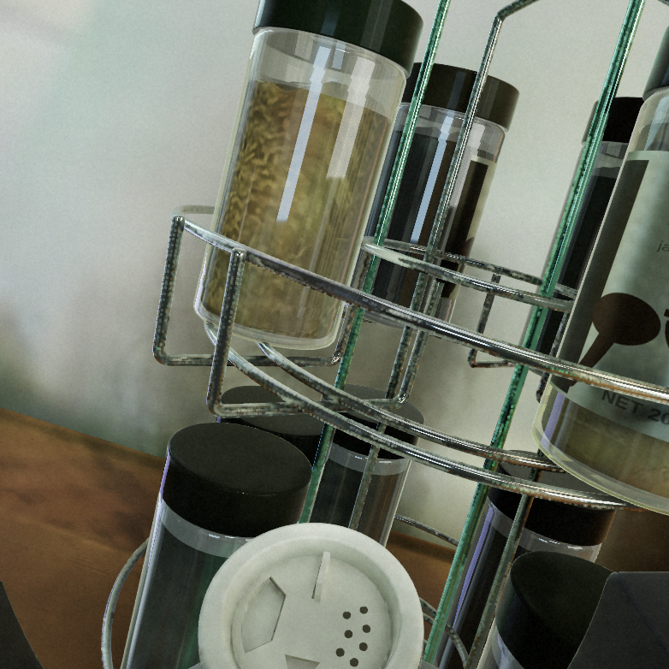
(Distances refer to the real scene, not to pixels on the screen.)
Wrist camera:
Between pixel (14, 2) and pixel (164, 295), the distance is 30.8 cm.
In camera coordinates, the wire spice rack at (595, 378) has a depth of 10.1 cm.
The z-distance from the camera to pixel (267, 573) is 12.3 cm.
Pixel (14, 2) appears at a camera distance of 34.5 cm.
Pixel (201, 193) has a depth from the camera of 35.4 cm.
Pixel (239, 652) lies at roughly 11.0 cm from the camera.
